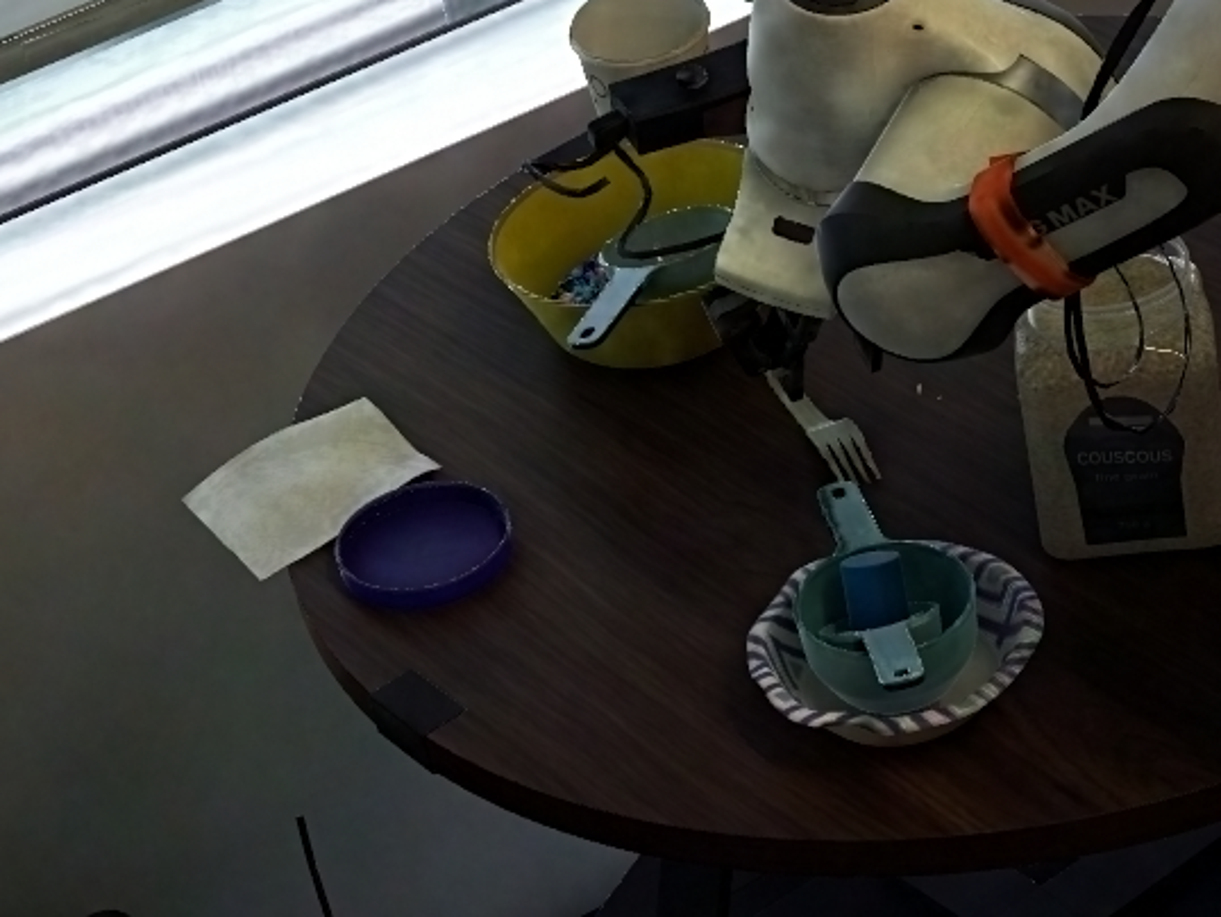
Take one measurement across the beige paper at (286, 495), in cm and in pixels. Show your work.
True span ~ 12.1 cm
Opposite edges: (220, 539), (393, 426)
Span in pixels = sqrt((393 - 220)**2 + (539 - 426)**2) = 207 px
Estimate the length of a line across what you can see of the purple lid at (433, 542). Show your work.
True span ~ 9.8 cm
Opposite edges: (338, 566), (510, 523)
Span in pixels = sqrt((510 - 338)**2 + (566 - 523)**2) = 177 px
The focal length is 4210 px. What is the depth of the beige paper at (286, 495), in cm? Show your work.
Depth = focal length * true span / span in pixels = 4210 * 12.1 / 207 = 246.1 cm
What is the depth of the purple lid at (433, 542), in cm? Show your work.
Depth = focal length * true span / span in pixels = 4210 * 9.8 / 177 = 233.1 cm
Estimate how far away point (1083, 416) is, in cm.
212.0
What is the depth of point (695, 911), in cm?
234.8
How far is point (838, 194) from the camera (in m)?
2.041
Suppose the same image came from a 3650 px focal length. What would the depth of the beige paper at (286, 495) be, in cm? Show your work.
Depth = focal length * true span / span in pixels = 3650 * 12.1 / 207 = 213.4 cm
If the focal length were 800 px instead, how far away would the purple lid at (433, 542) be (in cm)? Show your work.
Depth = focal length * true span / span in pixels = 800 * 9.8 / 177 = 44.3 cm
